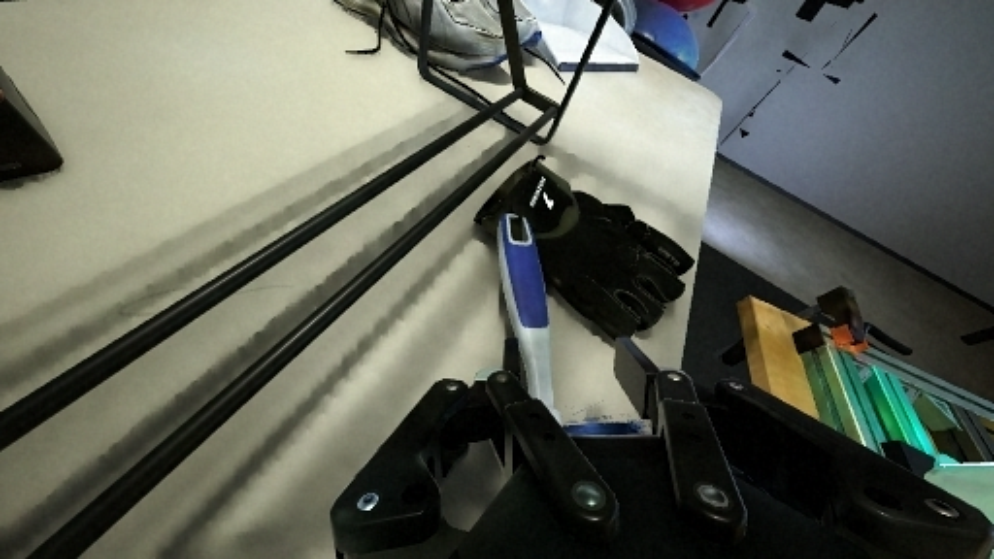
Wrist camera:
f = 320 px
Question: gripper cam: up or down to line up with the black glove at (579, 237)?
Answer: up

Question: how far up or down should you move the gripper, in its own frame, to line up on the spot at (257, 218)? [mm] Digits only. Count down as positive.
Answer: -69

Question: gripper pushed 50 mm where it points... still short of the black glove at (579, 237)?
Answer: Yes

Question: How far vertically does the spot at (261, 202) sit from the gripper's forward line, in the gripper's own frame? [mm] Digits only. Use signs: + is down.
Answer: -79

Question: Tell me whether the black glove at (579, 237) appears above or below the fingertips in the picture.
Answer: Above

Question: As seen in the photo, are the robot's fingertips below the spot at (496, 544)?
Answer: No

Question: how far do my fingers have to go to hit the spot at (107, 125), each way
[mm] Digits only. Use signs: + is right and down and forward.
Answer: -304, -131, 71

